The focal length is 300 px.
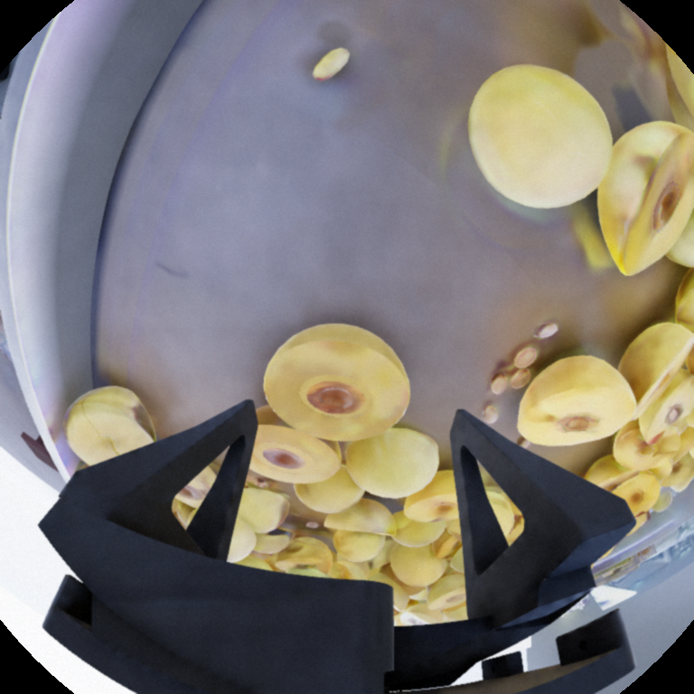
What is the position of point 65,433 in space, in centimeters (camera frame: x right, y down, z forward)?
(-20.6, 6.3, 14.8)

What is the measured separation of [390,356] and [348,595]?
9.0 cm

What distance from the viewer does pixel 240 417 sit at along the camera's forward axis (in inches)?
3.99

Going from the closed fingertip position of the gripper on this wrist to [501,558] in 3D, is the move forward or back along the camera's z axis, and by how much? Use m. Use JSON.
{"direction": "back", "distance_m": 0.056}

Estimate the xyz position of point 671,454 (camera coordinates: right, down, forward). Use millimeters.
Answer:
(283, 94, 142)

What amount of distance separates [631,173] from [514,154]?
0.043m

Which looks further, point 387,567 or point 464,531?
point 387,567

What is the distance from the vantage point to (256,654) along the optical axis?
24 mm

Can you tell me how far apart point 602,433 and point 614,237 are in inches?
4.73

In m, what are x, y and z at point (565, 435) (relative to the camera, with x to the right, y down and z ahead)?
(0.129, 0.052, 0.142)

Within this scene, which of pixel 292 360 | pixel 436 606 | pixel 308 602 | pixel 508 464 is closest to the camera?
pixel 308 602

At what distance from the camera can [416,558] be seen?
10.94 inches

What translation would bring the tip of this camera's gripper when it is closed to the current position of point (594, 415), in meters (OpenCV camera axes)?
(0.129, 0.008, 0.005)

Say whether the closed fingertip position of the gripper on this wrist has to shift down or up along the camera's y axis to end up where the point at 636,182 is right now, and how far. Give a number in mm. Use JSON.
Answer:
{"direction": "up", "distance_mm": 81}

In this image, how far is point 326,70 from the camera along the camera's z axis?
0.073m

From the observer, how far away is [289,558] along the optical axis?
10.58 inches

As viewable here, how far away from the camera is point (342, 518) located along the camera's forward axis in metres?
0.223

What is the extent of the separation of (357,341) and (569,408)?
0.374 feet

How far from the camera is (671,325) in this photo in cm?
10.3

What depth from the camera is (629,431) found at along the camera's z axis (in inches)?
6.53

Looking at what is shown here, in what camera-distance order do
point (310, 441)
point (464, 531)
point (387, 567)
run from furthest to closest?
point (387, 567) > point (310, 441) > point (464, 531)

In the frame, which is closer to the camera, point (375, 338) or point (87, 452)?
point (375, 338)

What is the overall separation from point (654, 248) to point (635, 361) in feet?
0.226

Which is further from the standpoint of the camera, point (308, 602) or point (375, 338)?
point (375, 338)

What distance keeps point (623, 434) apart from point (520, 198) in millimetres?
227

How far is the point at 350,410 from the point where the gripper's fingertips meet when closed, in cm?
1.7

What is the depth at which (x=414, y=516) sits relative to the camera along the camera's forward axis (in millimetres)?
214
